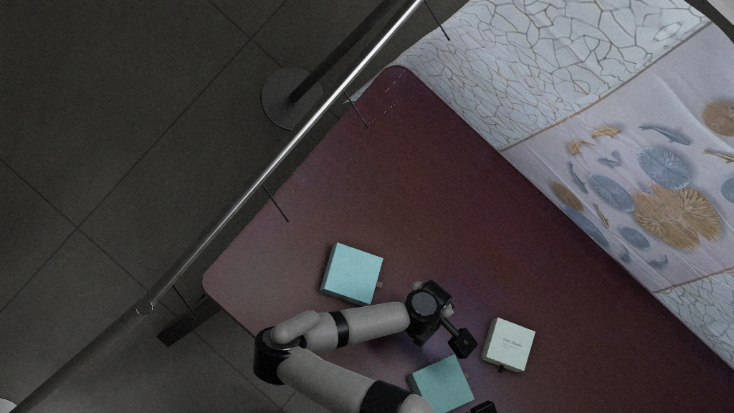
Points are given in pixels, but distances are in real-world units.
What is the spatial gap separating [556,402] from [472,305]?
246 mm

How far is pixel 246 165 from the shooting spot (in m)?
4.61

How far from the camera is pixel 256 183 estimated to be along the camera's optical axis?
2728mm

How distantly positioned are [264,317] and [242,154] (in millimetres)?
892

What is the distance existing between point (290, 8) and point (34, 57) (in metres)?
0.61

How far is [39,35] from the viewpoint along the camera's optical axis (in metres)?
4.53

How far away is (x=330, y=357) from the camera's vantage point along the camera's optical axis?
380.2 centimetres

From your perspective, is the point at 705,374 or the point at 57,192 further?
the point at 57,192

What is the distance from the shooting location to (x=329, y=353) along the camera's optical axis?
3.80 meters

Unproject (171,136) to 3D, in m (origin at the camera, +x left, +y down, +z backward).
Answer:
(0.437, -0.156, -4.570)

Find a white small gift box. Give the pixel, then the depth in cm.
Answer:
[510, 354], 386.6 cm

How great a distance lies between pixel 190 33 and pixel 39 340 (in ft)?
2.57

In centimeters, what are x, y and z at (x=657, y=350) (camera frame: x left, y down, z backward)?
(-56.8, 28.2, -399.1)

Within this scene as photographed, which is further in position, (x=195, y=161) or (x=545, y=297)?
(x=195, y=161)

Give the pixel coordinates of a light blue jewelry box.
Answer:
(434,383)

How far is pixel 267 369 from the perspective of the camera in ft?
11.10

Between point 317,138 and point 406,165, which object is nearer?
point 406,165

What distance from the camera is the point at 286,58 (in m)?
4.68

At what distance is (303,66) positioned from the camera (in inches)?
184.66
